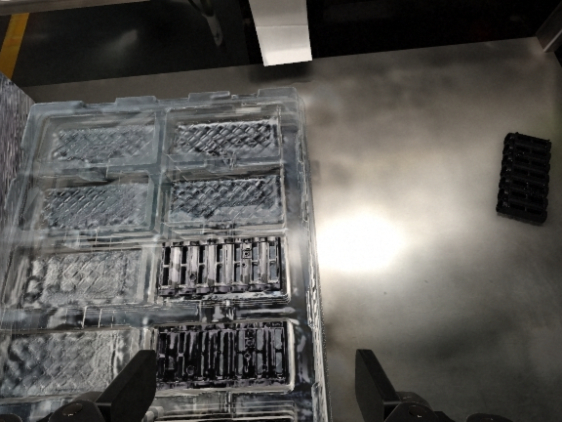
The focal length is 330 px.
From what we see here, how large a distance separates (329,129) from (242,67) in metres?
0.221

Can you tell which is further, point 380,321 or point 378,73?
point 378,73

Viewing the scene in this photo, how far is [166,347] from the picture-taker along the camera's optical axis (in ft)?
1.220

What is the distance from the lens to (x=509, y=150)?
0.552m

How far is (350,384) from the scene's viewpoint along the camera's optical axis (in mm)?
457

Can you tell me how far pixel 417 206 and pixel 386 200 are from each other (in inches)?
1.92

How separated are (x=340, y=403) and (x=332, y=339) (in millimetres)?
81

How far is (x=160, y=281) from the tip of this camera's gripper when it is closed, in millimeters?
276

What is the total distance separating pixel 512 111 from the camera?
0.600 meters

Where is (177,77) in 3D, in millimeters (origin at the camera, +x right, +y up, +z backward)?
(-206, 263, -661)

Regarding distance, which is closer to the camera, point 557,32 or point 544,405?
point 544,405

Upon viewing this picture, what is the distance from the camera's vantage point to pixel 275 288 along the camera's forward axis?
1.277ft

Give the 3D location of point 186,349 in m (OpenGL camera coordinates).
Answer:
(-0.105, -0.153, -0.371)

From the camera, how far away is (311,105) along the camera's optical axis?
62.4 centimetres

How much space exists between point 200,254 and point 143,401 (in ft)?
0.982

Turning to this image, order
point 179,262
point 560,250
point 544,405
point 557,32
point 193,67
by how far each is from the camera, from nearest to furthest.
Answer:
point 179,262, point 544,405, point 560,250, point 557,32, point 193,67

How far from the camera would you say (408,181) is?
56.1cm

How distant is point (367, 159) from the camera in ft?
1.898

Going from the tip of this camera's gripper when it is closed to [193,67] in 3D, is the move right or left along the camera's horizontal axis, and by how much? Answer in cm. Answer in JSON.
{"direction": "left", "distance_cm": 41.7}

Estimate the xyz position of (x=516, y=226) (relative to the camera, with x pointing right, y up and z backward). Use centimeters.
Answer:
(37.2, -2.4, -52.6)

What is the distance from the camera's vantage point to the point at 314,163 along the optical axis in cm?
58.0

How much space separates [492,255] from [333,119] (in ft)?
1.124

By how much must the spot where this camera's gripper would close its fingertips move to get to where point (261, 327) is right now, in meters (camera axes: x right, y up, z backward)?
(-0.011, -0.063, -0.218)

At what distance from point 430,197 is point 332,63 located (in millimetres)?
323

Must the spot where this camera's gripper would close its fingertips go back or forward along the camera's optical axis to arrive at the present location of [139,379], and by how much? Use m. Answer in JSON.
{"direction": "back", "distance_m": 0.031}

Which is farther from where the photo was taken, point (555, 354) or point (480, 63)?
point (480, 63)

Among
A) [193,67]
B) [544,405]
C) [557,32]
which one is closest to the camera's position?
[544,405]
